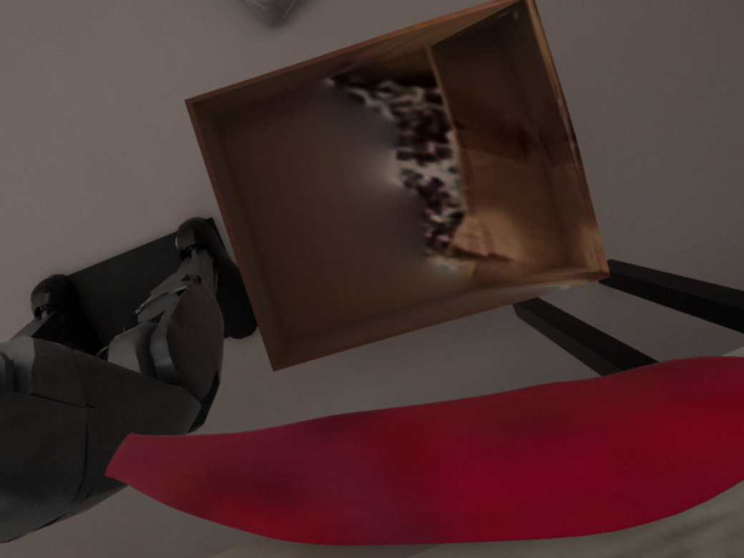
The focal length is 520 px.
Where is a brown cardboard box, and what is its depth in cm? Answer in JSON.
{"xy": [450, 162], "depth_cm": 63.0}
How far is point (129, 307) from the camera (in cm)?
82.8
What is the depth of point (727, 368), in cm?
8.5
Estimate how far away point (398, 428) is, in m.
0.094
